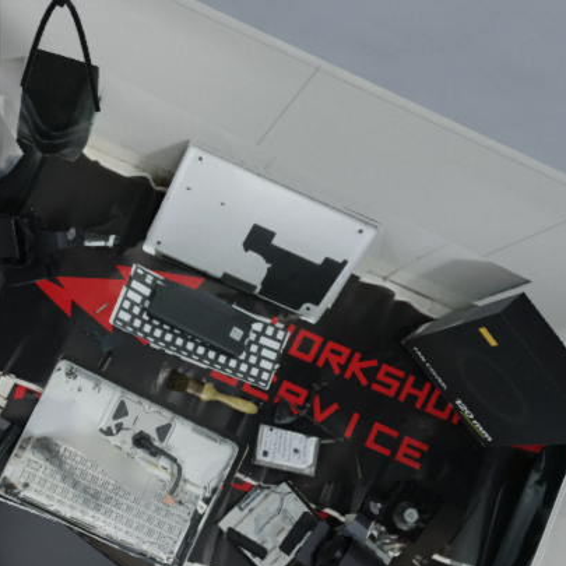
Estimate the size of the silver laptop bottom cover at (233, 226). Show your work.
Physical size ≈ 33.4 cm
Opposite edges: (165, 196), (348, 278)
Size in pixels = √((348 - 165)² + (278 - 196)²) = 201 px
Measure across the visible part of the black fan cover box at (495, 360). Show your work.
Physical size ≈ 25.2 cm
Opposite edges: (459, 313), (560, 444)
Size in pixels = √((560 - 459)² + (444 - 313)²) = 165 px
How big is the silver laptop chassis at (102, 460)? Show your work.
Physical size ≈ 33.2 cm
Opposite edges: (26, 423), (209, 512)
Size in pixels = √((209 - 26)² + (512 - 423)²) = 203 px
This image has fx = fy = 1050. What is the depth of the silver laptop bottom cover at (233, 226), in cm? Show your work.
Distance from the camera = focal length · physical size / size in pixels = 1050 · 33.4 / 201 = 174.5 cm
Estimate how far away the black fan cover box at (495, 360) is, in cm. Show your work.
Distance from the camera = focal length · physical size / size in pixels = 1050 · 25.2 / 165 = 160.4 cm
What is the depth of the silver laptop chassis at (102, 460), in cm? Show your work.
Distance from the camera = focal length · physical size / size in pixels = 1050 · 33.2 / 203 = 171.7 cm
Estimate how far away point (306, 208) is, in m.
1.70
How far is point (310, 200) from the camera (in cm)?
168.5
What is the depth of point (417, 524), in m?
1.79
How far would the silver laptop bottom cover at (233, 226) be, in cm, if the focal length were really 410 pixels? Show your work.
Distance from the camera = focal length · physical size / size in pixels = 410 · 33.4 / 201 = 68.1 cm
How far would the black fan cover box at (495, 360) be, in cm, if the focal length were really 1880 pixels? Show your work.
Distance from the camera = focal length · physical size / size in pixels = 1880 · 25.2 / 165 = 287.1 cm
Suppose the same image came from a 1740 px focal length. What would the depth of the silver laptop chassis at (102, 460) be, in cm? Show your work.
Distance from the camera = focal length · physical size / size in pixels = 1740 · 33.2 / 203 = 284.6 cm
